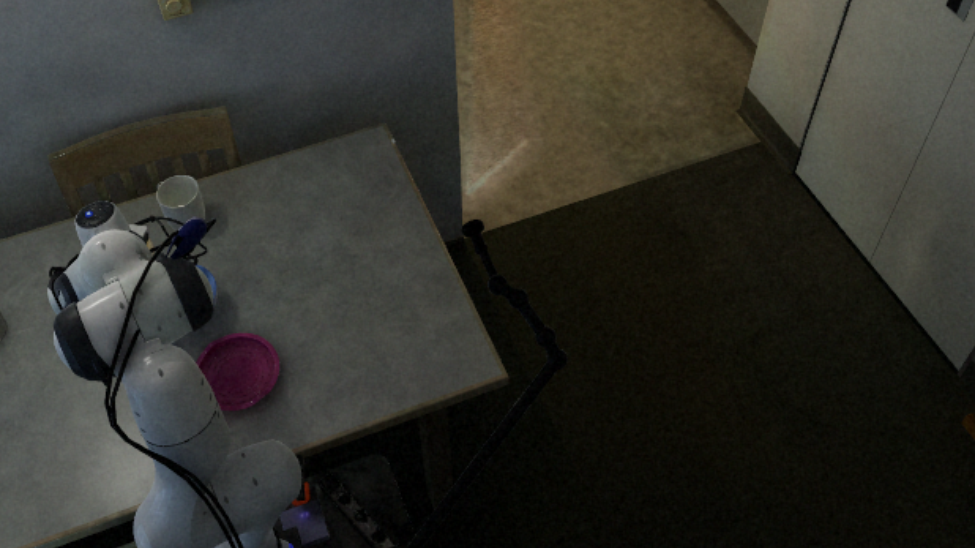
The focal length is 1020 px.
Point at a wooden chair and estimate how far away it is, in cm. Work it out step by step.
Position in the image: (145, 141)
Edge pixels: (58, 183), (231, 131)
Apparent size = √((231 − 58)² + (183 − 131)²) = 181 px
Physical size ≈ 41.8 cm
Depth = focal length × physical size ÷ apparent size = 1020 × 41.8 ÷ 181 = 235.6 cm
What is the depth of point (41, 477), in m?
1.958
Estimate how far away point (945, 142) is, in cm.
255.2
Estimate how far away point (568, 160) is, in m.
3.396
